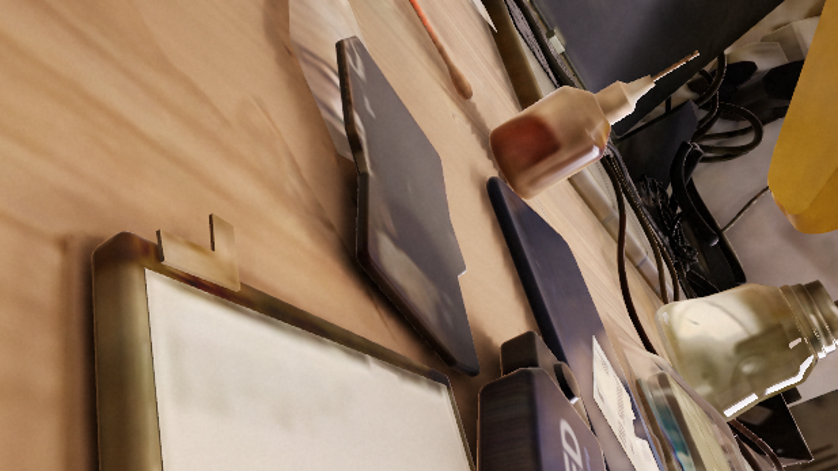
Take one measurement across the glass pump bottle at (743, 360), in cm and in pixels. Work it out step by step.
Real size ≈ 6.1 cm
Opposite edges: (711, 294), (763, 400)
Size in pixels = √((763 − 711)² + (400 − 294)²) = 118 px
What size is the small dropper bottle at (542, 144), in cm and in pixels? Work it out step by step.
Real size ≈ 3.6 cm
Opposite edges: (500, 169), (601, 111)
Size in pixels = √((601 − 500)² + (169 − 111)²) = 116 px
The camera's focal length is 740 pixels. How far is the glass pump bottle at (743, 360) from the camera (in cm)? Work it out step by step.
Depth = focal length × real size ÷ size in pixels = 740 × 6.1 ÷ 118 = 38.3 cm
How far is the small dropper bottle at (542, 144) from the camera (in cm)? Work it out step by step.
Depth = focal length × real size ÷ size in pixels = 740 × 3.6 ÷ 116 = 23.0 cm
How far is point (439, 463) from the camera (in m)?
0.10
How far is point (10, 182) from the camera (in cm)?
6.4
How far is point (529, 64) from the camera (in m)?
0.35
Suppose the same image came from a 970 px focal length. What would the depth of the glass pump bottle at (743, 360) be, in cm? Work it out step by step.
Depth = focal length × real size ÷ size in pixels = 970 × 6.1 ÷ 118 = 50.1 cm
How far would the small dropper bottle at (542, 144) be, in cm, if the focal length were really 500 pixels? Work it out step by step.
Depth = focal length × real size ÷ size in pixels = 500 × 3.6 ÷ 116 = 15.5 cm
